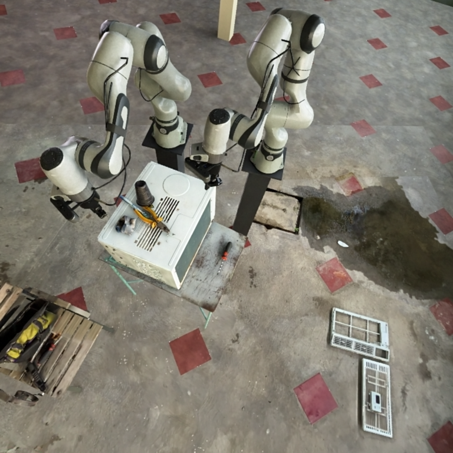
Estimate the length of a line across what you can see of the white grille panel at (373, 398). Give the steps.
Actual size ≈ 21.9 cm
Opposite edges: (360, 398), (390, 398)
Size in pixels = 390 - 360 = 30 px
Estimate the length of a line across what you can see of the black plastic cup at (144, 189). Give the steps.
Actual size ≈ 11.1 cm
Opposite edges: (143, 180), (146, 206)
Size in pixels = √((146 - 143)² + (206 - 180)²) = 26 px
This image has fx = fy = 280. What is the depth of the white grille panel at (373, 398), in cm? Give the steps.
Distance = focal length · actual size / size in pixels = 280 · 21.9 / 30 = 204.4 cm
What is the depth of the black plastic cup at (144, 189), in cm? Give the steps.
Distance = focal length · actual size / size in pixels = 280 · 11.1 / 26 = 119.5 cm
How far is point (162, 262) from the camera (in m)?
1.113
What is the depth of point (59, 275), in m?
2.127
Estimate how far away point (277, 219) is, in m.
2.578
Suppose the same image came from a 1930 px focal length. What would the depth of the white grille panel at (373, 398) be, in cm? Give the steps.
Distance = focal length · actual size / size in pixels = 1930 · 21.9 / 30 = 1408.9 cm
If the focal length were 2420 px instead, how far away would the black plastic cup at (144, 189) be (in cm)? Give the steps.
Distance = focal length · actual size / size in pixels = 2420 · 11.1 / 26 = 1033.2 cm
